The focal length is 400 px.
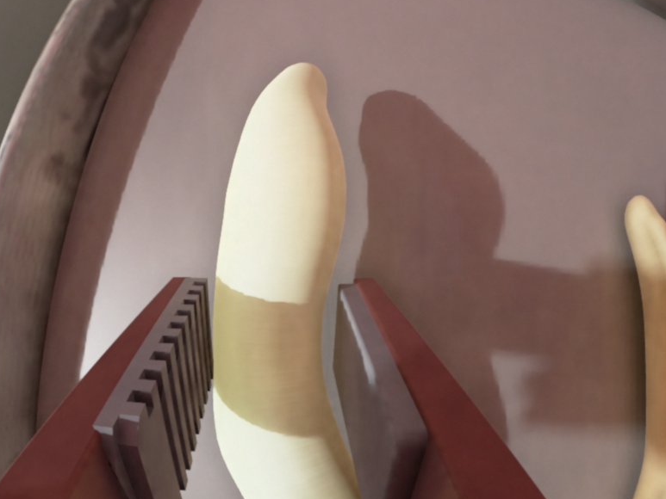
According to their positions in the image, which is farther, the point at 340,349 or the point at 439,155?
the point at 439,155

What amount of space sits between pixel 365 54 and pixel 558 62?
0.244 feet

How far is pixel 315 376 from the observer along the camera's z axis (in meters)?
0.064

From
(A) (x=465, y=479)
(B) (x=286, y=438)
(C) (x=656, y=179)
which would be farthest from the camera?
(C) (x=656, y=179)

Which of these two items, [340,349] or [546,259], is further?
[546,259]

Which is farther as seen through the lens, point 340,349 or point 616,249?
point 616,249

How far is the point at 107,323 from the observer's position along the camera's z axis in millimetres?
102

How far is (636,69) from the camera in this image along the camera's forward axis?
0.123 meters

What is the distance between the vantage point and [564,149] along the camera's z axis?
0.371 feet

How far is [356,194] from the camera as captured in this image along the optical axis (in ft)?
0.360

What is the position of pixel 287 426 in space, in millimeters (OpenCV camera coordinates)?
(-7, 29, 59)

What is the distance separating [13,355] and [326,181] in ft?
0.362

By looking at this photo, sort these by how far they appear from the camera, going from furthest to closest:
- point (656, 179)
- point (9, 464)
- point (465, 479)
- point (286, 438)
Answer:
point (656, 179)
point (9, 464)
point (286, 438)
point (465, 479)

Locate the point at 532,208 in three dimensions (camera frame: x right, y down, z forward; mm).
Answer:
(60, -13, 109)

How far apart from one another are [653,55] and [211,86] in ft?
0.630

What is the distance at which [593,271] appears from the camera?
0.104 meters

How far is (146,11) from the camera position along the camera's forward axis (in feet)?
0.423

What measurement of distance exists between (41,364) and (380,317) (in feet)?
0.369

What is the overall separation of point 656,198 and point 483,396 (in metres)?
0.097

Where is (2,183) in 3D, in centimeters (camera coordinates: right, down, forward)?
(-9.4, -2.1, 8.4)

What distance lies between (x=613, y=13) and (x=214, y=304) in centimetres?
20.6

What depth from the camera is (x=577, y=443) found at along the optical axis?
0.093 metres

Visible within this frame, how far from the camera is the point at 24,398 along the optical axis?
9.3cm
